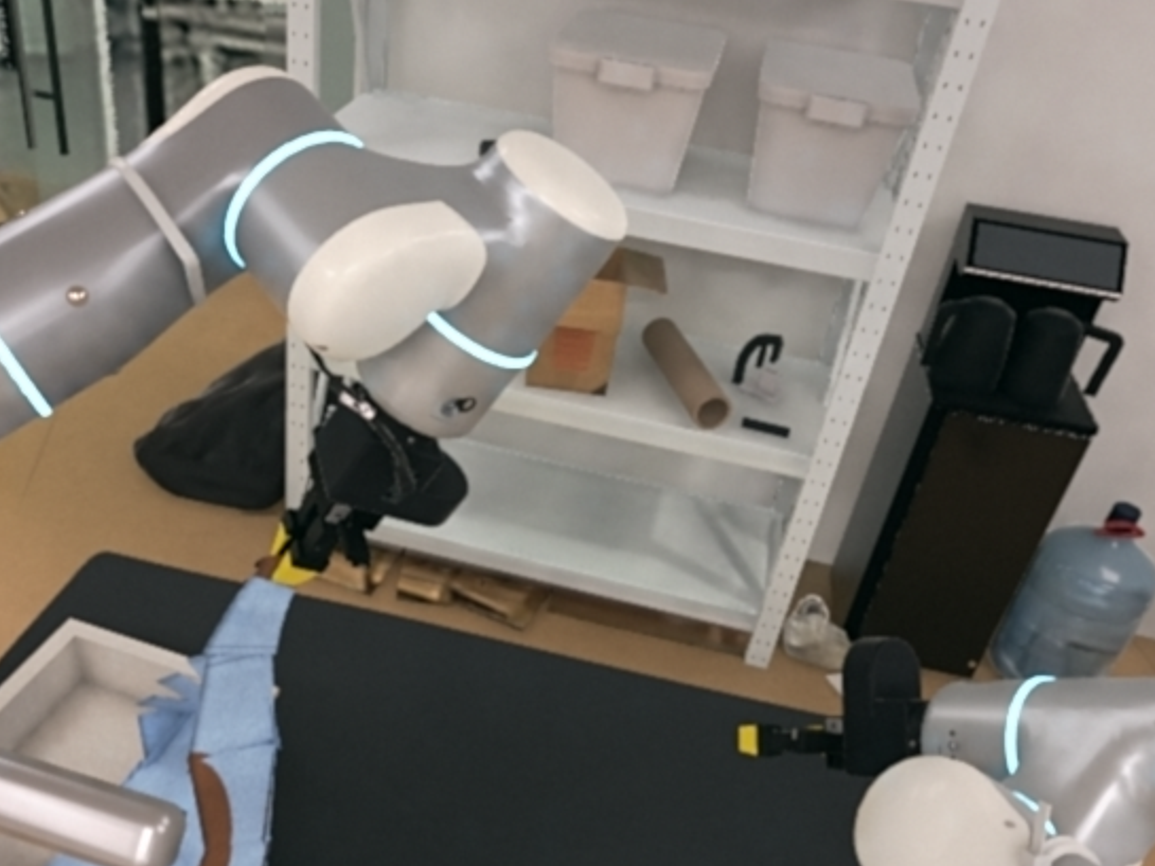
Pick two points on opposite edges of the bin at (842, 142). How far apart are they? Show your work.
Actual size ≈ 24.9 cm
Edge pixels: (758, 125), (896, 148)
Apparent size = √((896 − 758)² + (148 − 125)²) = 140 px
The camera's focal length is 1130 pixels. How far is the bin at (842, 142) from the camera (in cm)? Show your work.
Depth = focal length × actual size / apparent size = 1130 × 24.9 / 140 = 201.0 cm
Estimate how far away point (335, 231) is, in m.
0.617
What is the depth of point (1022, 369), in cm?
231.0
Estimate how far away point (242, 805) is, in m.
0.952
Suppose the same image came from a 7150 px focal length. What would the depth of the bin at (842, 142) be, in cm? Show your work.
Depth = focal length × actual size / apparent size = 7150 × 24.9 / 140 = 1271.7 cm
